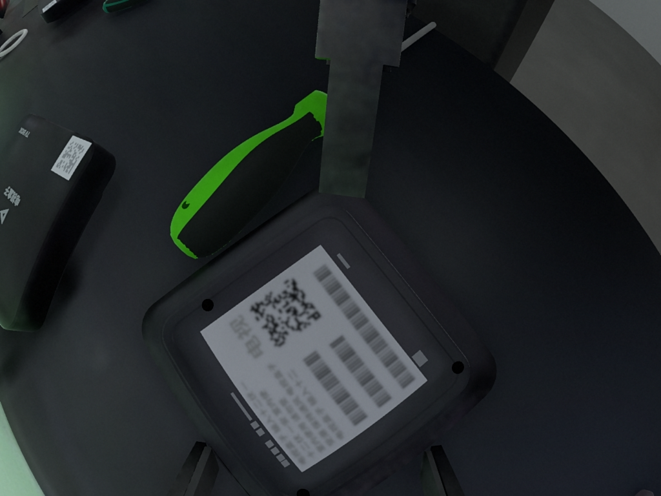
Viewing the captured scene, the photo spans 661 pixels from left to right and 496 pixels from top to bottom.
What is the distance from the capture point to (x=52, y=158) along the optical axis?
125mm

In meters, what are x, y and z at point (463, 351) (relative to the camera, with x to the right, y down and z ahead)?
(0.046, 0.036, 0.103)

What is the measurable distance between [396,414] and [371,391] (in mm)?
12

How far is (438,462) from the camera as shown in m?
0.09

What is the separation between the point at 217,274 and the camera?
113 mm

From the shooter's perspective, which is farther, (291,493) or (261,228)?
(261,228)

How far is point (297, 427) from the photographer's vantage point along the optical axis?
93mm

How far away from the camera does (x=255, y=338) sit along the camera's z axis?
0.10 m

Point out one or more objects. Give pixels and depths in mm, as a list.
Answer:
- black box [327,281]: 107 mm
- screwdriver [224,186]: 124 mm

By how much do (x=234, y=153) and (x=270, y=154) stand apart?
1.6 centimetres

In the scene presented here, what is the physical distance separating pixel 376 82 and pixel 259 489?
13.8 cm

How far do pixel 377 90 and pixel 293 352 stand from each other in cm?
8.5

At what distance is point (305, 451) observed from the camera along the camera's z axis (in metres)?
0.09

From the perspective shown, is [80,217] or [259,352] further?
[80,217]

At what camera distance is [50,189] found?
119 millimetres

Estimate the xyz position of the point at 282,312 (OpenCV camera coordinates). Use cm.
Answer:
(-1.6, 2.1, 10.4)

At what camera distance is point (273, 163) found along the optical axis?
0.13 m
